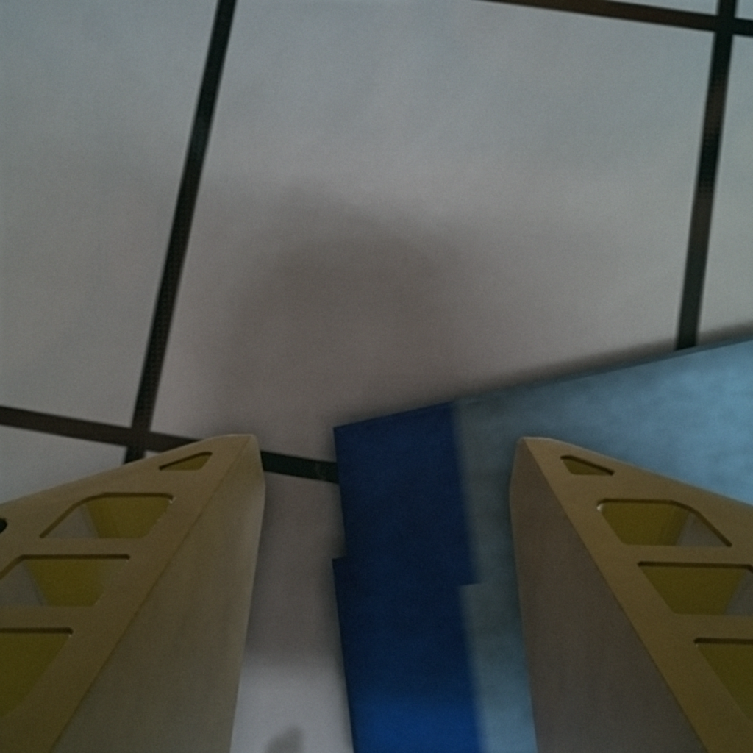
[request] Quick one: is the spot at x=195, y=310 leftward of the tool tip?
A: Yes
B: No
[reply] A
[request] Side offset from my fingertips to the spot at x=534, y=387?
A: 2.7 cm left
B: 2.7 cm right
[reply] B
[request] lateral offset of the spot at x=109, y=330 from the gripper fingers?
A: 5.4 cm right
B: 5.4 cm left
[reply] B
